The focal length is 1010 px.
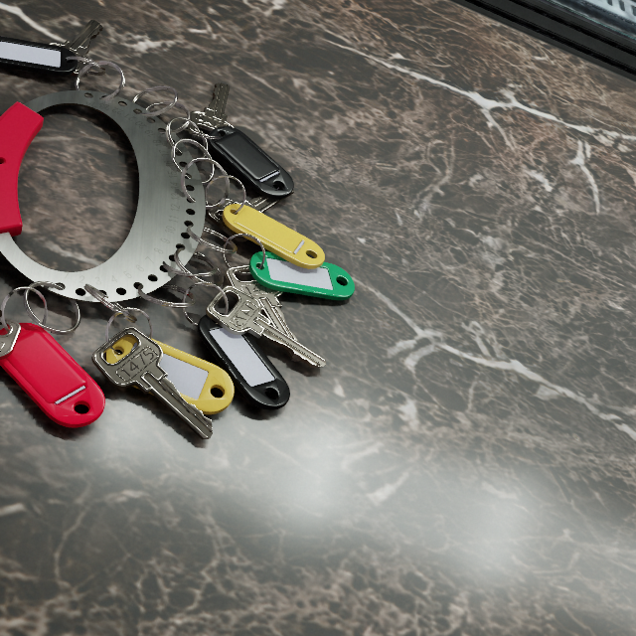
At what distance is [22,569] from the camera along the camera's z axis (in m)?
0.307

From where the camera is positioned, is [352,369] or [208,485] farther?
[352,369]

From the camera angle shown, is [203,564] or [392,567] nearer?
[203,564]

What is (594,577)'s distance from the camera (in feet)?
1.270

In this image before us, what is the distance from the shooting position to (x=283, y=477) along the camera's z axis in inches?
14.42

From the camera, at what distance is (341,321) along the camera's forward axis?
0.433 metres

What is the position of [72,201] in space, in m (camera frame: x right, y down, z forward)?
(-0.103, -0.049, 0.424)

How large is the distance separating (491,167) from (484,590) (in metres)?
0.271

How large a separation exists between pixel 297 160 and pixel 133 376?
0.580 ft

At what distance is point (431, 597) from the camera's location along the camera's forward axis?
13.94 inches

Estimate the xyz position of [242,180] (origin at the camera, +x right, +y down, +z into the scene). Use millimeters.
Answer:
(-35, -64, 474)

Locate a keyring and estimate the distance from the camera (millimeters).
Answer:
(166, 177), 446 millimeters

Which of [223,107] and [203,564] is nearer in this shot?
[203,564]

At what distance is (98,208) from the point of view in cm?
42.7

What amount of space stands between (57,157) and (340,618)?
0.232 m

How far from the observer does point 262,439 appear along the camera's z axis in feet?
1.229

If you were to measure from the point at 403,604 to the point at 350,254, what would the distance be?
174mm

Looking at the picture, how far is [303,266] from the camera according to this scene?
43.8 cm
